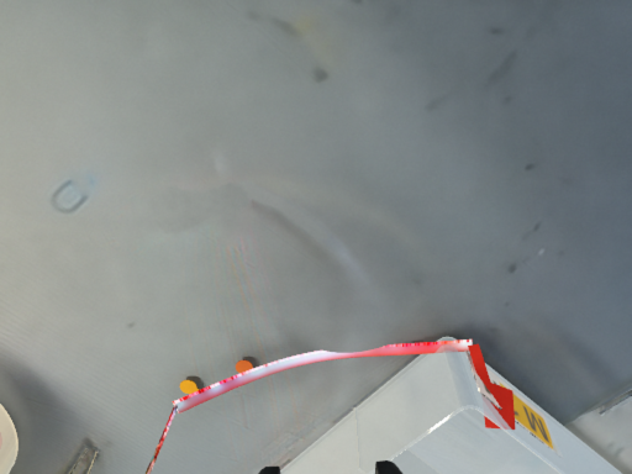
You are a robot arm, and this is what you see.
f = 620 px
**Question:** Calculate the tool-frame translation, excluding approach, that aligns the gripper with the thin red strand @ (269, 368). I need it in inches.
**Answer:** 0.6 inches to the left, then 0.8 inches down

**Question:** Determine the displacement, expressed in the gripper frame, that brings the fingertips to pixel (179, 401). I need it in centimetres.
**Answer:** 3.8 centimetres to the left, then 1.6 centimetres down, then 5.1 centimetres forward

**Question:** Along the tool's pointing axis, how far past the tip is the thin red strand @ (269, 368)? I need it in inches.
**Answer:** 3.0 inches

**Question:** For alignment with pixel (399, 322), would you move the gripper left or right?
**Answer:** right

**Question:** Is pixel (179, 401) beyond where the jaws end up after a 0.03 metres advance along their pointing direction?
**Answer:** yes

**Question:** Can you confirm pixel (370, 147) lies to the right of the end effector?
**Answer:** yes

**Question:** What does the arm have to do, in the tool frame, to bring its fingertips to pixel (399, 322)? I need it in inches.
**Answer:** 1.0 inches to the right, then 0.4 inches down, then 3.4 inches forward

